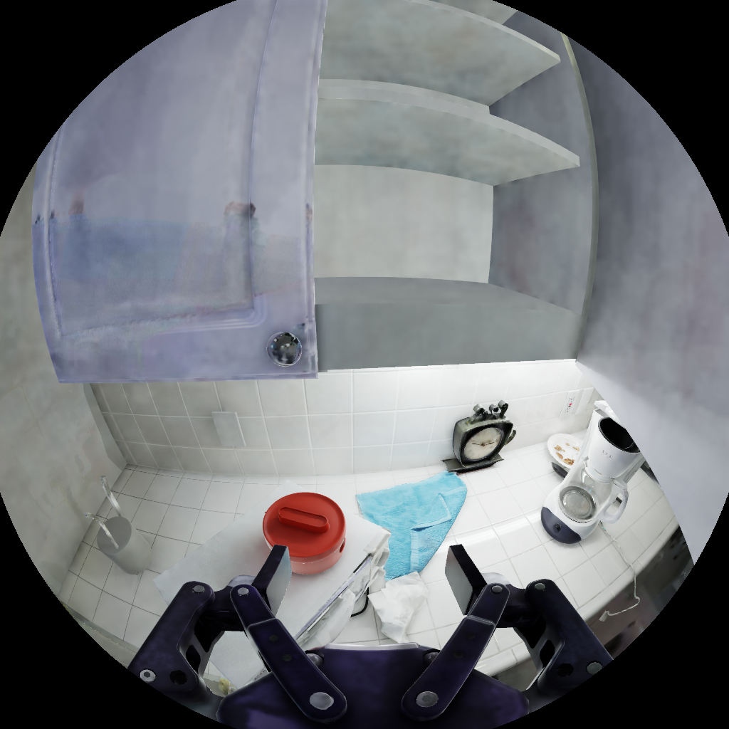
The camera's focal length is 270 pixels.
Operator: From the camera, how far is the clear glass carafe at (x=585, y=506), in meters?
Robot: The clear glass carafe at (x=585, y=506) sits about 0.424 m away.
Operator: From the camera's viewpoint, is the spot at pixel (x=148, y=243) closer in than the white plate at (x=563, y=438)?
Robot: Yes
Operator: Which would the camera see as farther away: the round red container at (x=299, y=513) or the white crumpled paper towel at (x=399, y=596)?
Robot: The white crumpled paper towel is the more distant one.
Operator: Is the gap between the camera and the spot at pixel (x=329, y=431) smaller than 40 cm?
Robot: No
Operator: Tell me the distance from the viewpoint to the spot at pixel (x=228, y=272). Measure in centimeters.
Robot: That's 20.8 cm.
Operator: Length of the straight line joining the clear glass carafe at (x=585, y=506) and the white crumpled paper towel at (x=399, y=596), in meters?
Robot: It's about 0.487 m.
